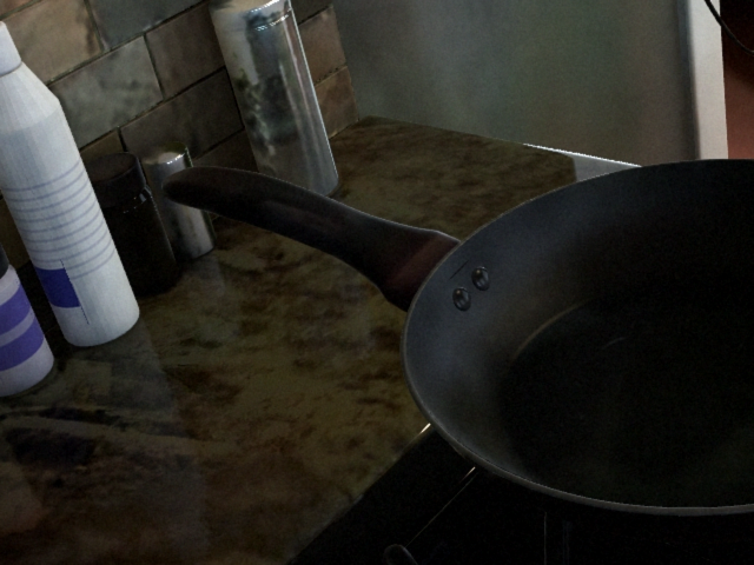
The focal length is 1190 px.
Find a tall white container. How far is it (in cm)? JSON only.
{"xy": [94, 301], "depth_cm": 72.5}
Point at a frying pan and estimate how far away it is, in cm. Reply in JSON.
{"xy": [529, 358], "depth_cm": 46.5}
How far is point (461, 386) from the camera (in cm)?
44.1
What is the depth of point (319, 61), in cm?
90.3
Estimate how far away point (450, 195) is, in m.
0.806
